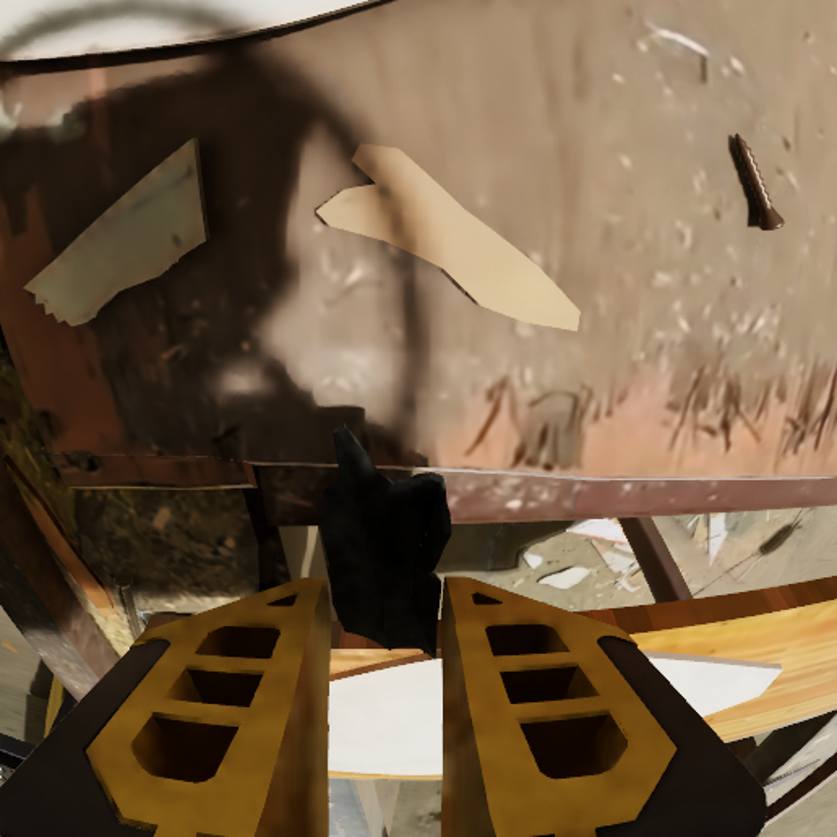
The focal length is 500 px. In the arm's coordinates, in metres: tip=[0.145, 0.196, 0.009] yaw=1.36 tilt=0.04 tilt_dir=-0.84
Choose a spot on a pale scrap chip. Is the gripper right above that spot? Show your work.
Pale scrap chip: at (150, 218)
Going straight down, the gripper lands at: (390, 486)
Offset right in the image ≈ -0.044 m
Offset up in the image ≈ 0.067 m
Image right, in the arm's axes = (cos(yaw), sin(yaw)) = (cos(1.36), sin(1.36)) = (0.209, 0.978)
Image up, in the arm's axes = (-sin(yaw), cos(yaw)) = (-0.978, 0.209)
Move = offset right × image right + offset up × image up = -0.044 × (0.209, 0.978) + 0.067 × (-0.978, 0.209) = (-0.075, -0.029) m
New position = tip + move = (0.145, 0.196) + (-0.075, -0.029) = (0.070, 0.167) m
Length of the move = √((-0.075)² + (-0.029)²) = 0.080 m
Lined up (within 0.02 m)? 0.080 ≥ 0.02, so no
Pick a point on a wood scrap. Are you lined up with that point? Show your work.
Wood scrap: at (506, 281)
Going straight down, the gripper lands at: (390, 486)
Offset right in the image ≈ 0.021 m
Offset up in the image ≈ 0.053 m
Image right, in the arm's axes = (cos(yaw), sin(yaw)) = (cos(1.36), sin(1.36)) = (0.209, 0.978)
Image up, in the arm's axes = (-sin(yaw), cos(yaw)) = (-0.978, 0.209)
Move = offset right × image right + offset up × image up = 0.021 × (0.209, 0.978) + 0.053 × (-0.978, 0.209) = (-0.047, 0.032) m
New position = tip + move = (0.145, 0.196) + (-0.047, 0.032) = (0.098, 0.228) m
Length of the move = √((-0.047)² + 0.032²) = 0.057 m
Lined up (within 0.02 m)? 0.057 ≥ 0.02, so no
